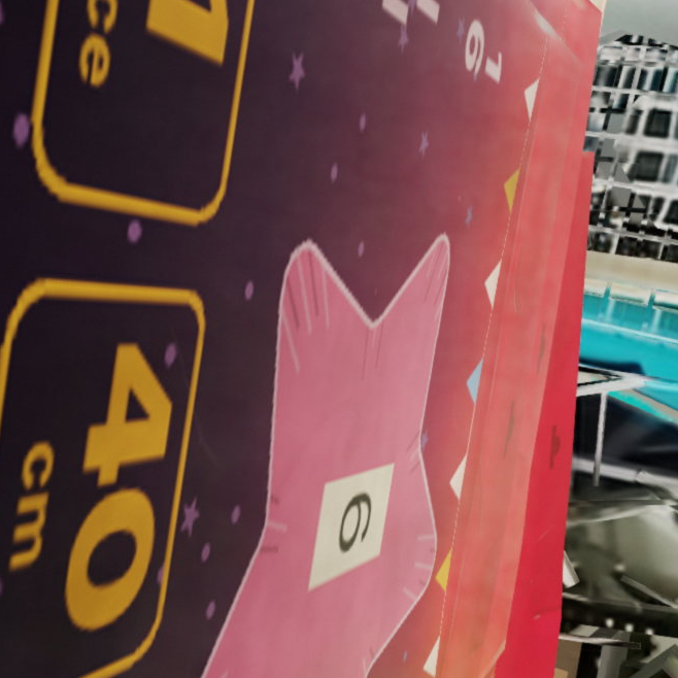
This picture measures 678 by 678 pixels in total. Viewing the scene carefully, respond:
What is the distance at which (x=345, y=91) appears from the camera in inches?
6.23

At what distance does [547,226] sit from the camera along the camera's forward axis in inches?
11.46

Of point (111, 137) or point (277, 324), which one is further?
point (277, 324)

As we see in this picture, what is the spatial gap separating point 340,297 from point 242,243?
0.033m

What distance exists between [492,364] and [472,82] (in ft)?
0.229

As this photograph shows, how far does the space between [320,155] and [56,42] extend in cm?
5.8

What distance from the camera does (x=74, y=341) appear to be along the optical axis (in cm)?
10.9

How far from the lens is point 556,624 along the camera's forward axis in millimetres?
391

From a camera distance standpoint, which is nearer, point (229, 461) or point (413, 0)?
point (229, 461)

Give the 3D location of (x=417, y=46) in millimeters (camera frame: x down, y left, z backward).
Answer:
(-42, -11, -181)

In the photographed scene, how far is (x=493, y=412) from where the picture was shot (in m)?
0.270

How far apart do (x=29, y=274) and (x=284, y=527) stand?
0.234ft

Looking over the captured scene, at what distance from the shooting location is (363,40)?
0.528 ft

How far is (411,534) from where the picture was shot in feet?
0.729

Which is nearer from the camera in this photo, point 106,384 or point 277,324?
point 106,384

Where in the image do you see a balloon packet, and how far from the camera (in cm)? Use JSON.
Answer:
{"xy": [278, 465], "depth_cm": 15.8}

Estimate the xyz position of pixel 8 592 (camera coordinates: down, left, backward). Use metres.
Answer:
(0.022, 0.028, -0.106)

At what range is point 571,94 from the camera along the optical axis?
0.290 metres
